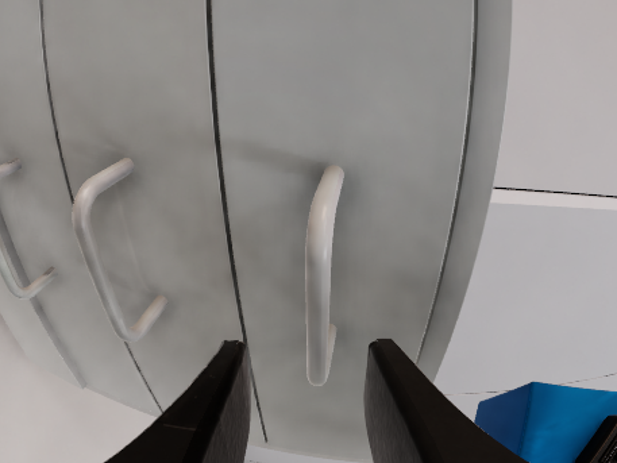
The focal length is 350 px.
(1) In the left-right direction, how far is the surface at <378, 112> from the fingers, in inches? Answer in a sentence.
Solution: The left/right displacement of the surface at <378, 112> relative to the tool tip is 0.8 in right.
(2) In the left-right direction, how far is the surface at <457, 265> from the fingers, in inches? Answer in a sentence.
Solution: The left/right displacement of the surface at <457, 265> relative to the tool tip is 2.0 in right.
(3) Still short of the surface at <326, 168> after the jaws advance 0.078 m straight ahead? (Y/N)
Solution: N
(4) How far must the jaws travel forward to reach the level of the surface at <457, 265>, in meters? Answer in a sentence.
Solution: Counting only the direction the gripper points, the surface at <457, 265> is ahead of the jaw tips by 0.036 m.
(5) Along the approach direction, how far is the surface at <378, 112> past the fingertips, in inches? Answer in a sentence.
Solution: Along where the gripper points, the separation between its tips and the surface at <378, 112> is 1.2 in.
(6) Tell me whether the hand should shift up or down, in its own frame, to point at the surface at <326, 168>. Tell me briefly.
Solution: Go up.
